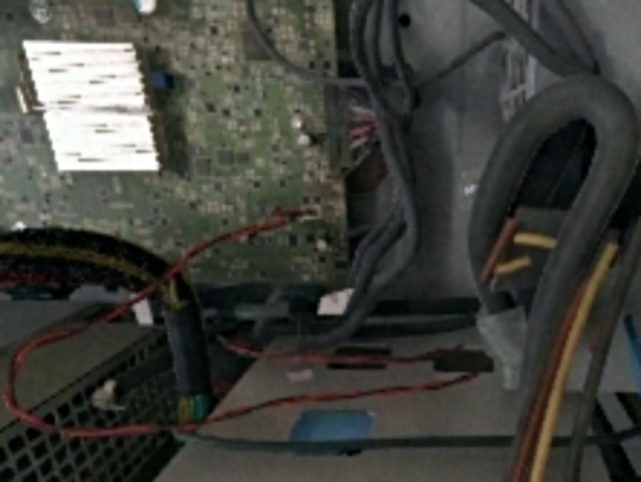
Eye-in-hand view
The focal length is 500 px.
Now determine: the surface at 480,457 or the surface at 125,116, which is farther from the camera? the surface at 125,116
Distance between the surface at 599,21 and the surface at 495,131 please 3.8 inches
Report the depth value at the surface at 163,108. 9.1 inches
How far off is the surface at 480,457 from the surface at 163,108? 7.2 inches
